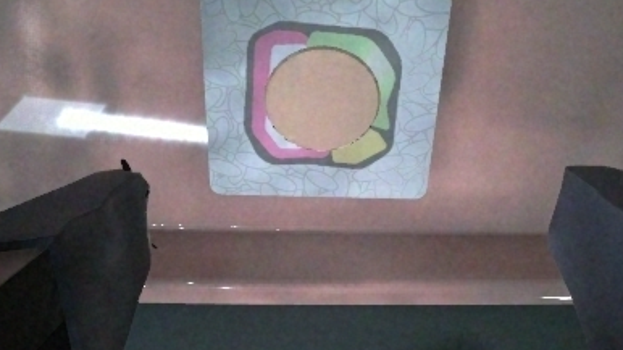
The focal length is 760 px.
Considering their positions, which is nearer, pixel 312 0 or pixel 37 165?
pixel 312 0

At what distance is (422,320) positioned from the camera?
0.583 feet

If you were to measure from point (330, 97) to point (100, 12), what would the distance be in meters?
0.05

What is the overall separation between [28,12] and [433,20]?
0.07 meters

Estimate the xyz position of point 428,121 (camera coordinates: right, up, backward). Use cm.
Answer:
(1.9, 0.9, -12.3)

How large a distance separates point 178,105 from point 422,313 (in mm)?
75

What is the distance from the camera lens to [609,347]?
86 millimetres

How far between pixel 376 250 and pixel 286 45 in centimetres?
5.9

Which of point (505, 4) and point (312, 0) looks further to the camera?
point (505, 4)

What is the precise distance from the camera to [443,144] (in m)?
0.15

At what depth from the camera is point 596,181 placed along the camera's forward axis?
0.293ft

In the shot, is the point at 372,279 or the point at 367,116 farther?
the point at 372,279

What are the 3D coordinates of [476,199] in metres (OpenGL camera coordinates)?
(0.034, -0.005, -0.157)

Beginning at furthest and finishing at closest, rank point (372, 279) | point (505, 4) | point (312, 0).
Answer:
point (372, 279), point (505, 4), point (312, 0)

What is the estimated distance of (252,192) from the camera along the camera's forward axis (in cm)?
13.0

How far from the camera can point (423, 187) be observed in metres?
0.13

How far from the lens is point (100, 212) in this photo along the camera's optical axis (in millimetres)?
84

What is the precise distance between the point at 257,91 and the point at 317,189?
2.1 centimetres

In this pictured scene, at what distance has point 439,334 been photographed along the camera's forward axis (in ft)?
0.59

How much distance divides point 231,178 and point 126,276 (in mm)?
38

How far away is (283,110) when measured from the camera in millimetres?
121

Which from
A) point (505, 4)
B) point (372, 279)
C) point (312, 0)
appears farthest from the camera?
point (372, 279)

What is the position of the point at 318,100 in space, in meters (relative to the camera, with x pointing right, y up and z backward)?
(0.001, 0.012, -0.120)
